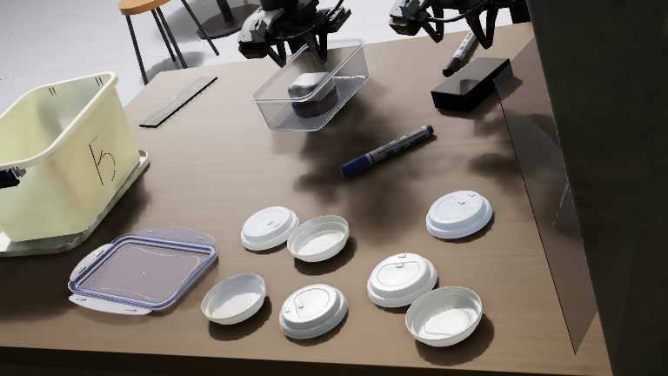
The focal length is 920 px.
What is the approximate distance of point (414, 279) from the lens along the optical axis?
40.09 inches

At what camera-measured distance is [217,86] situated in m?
1.736

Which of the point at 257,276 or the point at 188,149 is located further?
the point at 188,149

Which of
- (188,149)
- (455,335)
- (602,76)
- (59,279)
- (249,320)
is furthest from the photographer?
(188,149)

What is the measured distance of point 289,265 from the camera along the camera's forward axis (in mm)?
1156

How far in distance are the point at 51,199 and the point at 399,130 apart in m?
0.526

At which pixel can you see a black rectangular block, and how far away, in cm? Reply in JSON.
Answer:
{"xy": [466, 80], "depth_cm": 135.6}

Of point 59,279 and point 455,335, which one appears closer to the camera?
point 455,335

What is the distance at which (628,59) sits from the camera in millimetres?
642

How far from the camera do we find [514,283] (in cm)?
98.7

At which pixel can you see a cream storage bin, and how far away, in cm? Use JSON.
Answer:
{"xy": [73, 125], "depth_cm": 136.8}

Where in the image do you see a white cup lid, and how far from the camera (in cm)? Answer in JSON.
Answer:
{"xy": [387, 277], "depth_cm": 103.9}

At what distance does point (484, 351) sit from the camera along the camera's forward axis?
0.916 metres

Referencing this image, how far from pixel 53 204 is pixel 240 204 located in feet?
0.936

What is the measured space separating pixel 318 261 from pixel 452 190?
0.645 feet

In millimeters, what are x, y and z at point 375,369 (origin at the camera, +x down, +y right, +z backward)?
(189, 43, -954)

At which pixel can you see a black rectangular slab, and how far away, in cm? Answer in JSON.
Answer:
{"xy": [155, 121], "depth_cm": 167.9}

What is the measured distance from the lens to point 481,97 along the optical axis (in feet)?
4.408

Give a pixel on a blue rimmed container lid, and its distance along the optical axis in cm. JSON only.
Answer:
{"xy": [170, 269], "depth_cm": 123.6}

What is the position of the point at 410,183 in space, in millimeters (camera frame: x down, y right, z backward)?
(-6, 102, -1226)

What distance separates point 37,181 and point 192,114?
0.389 m

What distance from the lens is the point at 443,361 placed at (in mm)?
922
